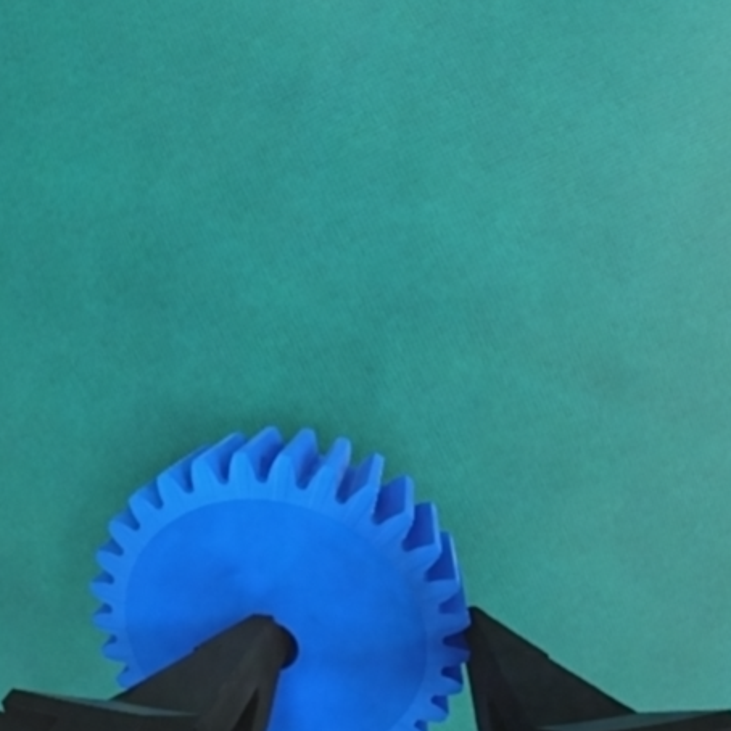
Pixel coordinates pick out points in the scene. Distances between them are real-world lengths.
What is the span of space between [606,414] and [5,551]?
8.98 inches

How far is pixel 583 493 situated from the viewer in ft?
0.60

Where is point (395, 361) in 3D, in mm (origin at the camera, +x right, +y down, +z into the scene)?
(9, -1, 182)

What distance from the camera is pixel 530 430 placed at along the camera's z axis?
7.20 inches

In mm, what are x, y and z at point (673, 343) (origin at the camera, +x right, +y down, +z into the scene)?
(100, -8, 177)

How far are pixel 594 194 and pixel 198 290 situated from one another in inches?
5.04

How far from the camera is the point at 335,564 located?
129 millimetres

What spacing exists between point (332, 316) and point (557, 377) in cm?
7.3

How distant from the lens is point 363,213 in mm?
177

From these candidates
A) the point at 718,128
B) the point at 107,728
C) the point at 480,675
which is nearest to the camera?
the point at 107,728

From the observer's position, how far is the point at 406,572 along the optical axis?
0.421ft

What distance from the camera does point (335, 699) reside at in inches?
5.23

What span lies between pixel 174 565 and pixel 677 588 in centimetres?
17.2

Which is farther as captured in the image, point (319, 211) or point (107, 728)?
point (319, 211)

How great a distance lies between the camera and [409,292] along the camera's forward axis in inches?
7.07

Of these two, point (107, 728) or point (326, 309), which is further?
point (326, 309)

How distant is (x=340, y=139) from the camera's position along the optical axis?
0.17 m
